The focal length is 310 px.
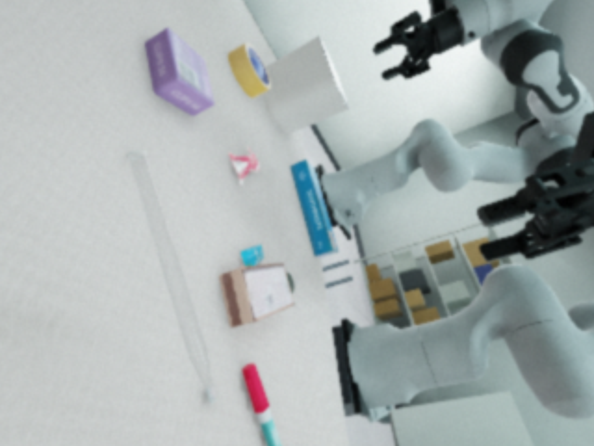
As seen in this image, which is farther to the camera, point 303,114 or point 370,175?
point 370,175

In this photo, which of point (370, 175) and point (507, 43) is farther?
point (370, 175)

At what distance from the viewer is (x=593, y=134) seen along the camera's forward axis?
31.8 cm

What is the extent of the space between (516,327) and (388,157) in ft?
1.681

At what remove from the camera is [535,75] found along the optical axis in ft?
1.921

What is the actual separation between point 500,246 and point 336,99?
45.5 centimetres

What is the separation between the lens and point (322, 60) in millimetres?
641

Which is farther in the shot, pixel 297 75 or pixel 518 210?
pixel 297 75

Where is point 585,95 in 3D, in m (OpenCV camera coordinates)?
(0.692, -0.305, 0.724)

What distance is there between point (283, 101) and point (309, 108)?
0.203ft

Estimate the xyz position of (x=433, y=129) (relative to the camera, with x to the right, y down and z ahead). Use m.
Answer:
(0.383, -0.264, 0.860)

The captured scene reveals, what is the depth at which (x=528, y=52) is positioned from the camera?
0.563 metres

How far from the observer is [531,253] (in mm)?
377

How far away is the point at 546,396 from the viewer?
49.3 cm

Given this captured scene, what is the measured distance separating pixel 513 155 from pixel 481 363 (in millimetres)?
610

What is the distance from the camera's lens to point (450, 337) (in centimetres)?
57.4

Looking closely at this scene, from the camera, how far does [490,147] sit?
85.7cm
